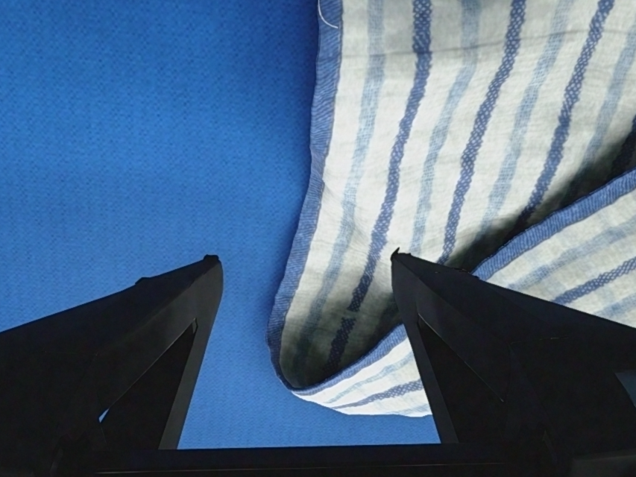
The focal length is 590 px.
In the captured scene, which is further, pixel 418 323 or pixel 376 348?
pixel 376 348

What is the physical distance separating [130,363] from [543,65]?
14.2cm

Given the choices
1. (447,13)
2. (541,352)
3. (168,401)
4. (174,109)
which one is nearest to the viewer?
(541,352)

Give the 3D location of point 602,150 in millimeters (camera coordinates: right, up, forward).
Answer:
(92, 28, 191)

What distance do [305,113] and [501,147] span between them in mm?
62

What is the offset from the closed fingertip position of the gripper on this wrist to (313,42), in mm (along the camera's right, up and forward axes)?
(2, 69, 12)

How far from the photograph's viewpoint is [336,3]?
0.152 meters

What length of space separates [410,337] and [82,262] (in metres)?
0.124

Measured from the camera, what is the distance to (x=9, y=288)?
216 mm

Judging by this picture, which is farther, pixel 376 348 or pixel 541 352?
pixel 376 348

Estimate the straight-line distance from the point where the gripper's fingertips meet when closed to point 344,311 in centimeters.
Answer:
6.1

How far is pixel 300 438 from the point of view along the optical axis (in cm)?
26.1

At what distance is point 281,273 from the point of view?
0.216m

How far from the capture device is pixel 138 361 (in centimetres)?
10.5

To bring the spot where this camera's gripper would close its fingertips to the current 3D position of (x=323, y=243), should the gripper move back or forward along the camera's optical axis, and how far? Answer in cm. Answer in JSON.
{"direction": "forward", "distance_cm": 4.2}

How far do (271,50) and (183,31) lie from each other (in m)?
0.026

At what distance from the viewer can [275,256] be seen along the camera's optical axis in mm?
212

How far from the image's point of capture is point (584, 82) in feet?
0.592

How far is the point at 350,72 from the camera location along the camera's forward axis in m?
0.157

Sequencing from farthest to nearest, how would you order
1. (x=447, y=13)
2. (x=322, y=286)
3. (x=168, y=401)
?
1. (x=322, y=286)
2. (x=447, y=13)
3. (x=168, y=401)

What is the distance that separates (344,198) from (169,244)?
0.219 ft

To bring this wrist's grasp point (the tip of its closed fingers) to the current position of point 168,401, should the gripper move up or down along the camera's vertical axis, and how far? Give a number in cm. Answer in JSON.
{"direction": "down", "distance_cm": 2.4}

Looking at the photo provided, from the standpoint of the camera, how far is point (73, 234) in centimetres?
20.5

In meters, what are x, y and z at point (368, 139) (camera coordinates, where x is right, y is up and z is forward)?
(0.014, 0.028, 0.169)

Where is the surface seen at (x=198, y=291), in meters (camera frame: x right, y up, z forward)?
(-0.029, -0.013, 0.143)

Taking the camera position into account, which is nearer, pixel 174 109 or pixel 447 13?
pixel 447 13

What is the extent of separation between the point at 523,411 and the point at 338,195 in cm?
10.6
